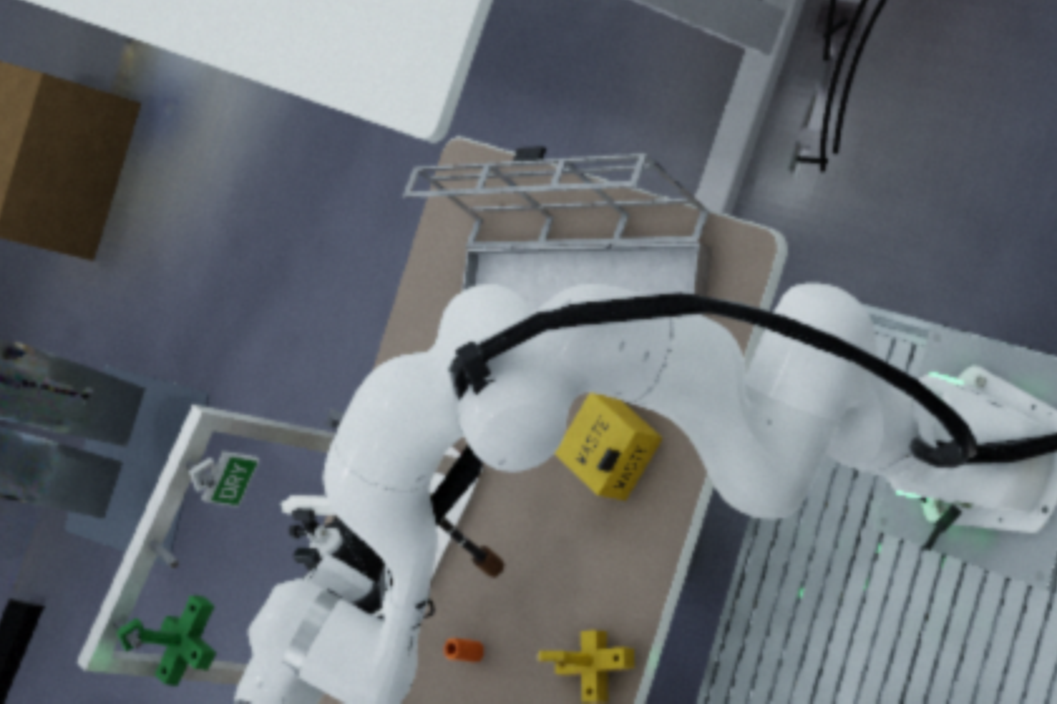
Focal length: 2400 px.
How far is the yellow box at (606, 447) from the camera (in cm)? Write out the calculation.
True size: about 10.4 cm
Endpoints: (586, 483), (629, 409)
Apparent size = sqrt((629 - 586)^2 + (483 - 409)^2) = 86 px
Distance from the camera = focal length * true size / apparent size = 2400 * 10.4 / 86 = 290.2 cm
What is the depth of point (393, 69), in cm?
345.6
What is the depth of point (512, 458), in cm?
237.3
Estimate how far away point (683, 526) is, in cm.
286.0
